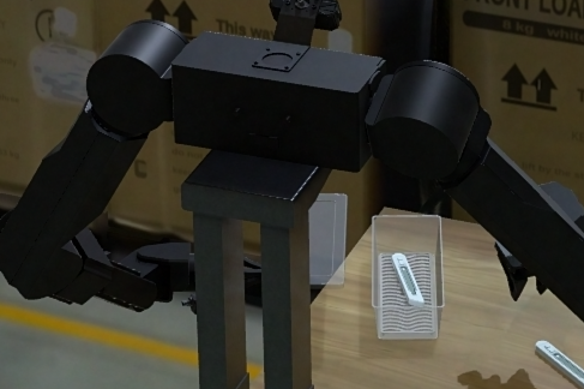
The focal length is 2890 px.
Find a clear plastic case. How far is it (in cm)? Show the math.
Location: (422, 319)
Opposite edges: (371, 277), (443, 277)
Span in pixels = 443 − 371 = 72 px
Real span ≈ 11.1 cm
Depth = focal length × real span ÷ span in pixels = 2890 × 11.1 ÷ 72 = 445.5 cm
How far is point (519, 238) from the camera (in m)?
3.795
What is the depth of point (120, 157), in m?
3.913
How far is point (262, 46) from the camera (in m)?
3.816
